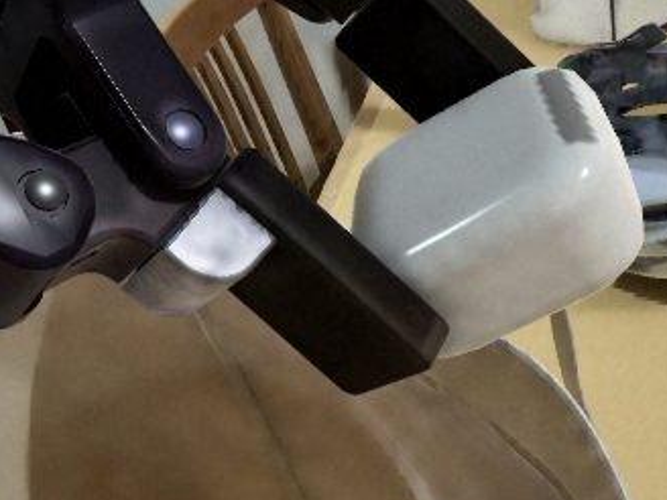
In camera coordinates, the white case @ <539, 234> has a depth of 0.113 m.
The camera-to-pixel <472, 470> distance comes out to 0.209 m.
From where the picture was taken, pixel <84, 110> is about 0.123 m away.
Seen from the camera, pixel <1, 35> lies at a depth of 0.111 m.
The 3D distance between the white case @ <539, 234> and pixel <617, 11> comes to 0.945 m.
